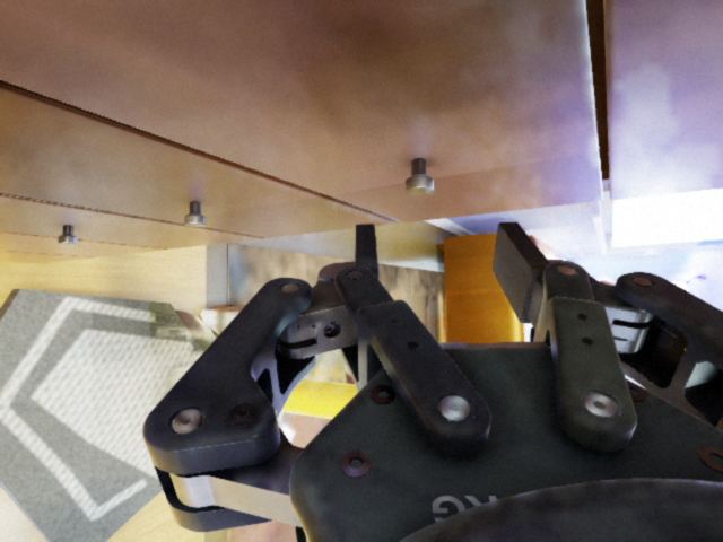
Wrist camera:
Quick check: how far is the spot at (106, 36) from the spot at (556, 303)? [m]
0.141 metres
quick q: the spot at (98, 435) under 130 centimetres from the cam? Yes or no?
yes
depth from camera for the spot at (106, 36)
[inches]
4.9 inches
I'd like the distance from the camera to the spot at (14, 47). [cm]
12.8 centimetres
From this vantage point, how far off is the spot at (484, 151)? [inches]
8.9 inches
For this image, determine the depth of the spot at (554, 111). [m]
0.178 metres
